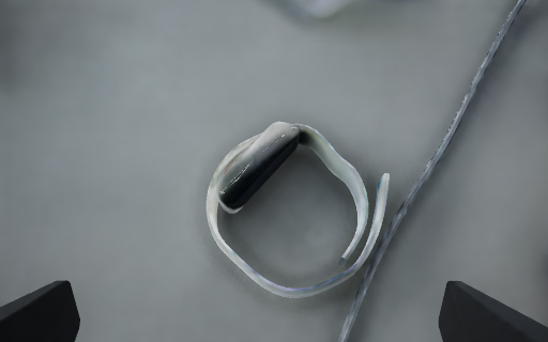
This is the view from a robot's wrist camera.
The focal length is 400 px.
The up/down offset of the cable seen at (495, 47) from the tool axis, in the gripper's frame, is 4.2cm up.
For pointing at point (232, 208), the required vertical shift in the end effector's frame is down.
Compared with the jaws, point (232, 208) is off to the left.
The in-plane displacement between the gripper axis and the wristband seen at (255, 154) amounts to 0.4cm left and 0.9cm up.
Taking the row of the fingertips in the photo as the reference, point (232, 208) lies above it.
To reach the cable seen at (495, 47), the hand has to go right.
